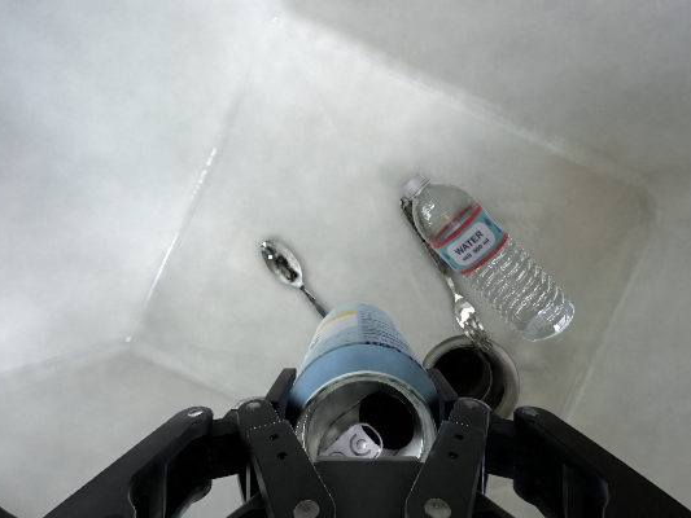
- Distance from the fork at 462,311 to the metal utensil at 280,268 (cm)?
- approx 20.3 cm
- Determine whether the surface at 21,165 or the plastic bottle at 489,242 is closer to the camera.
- The surface at 21,165, I think.
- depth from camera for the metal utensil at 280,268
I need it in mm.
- The camera is 326 mm from the metal utensil at 280,268.
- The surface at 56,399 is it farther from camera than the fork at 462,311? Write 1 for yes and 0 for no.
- 0
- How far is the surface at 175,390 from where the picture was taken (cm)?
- Somewhere near 29.4 cm.
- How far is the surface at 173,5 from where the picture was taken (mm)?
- About 219 mm.
